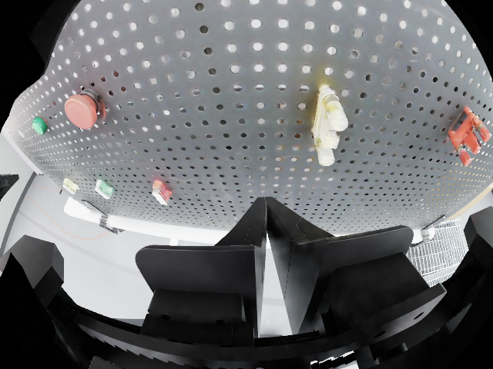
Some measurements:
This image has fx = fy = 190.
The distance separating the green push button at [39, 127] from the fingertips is 0.29 meters.
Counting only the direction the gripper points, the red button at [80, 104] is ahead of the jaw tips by 0.03 meters.
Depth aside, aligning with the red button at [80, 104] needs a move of 0.15 meters left and 0.07 meters up.
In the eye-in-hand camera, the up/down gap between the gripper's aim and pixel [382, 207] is 0.08 meters down.
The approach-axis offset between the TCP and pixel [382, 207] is 0.12 meters.
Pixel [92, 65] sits 0.18 meters from the gripper's fingertips.
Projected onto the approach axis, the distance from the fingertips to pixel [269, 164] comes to 0.09 meters.
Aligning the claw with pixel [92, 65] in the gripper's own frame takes 0.14 meters left and 0.10 meters up.
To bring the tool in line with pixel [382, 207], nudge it right.
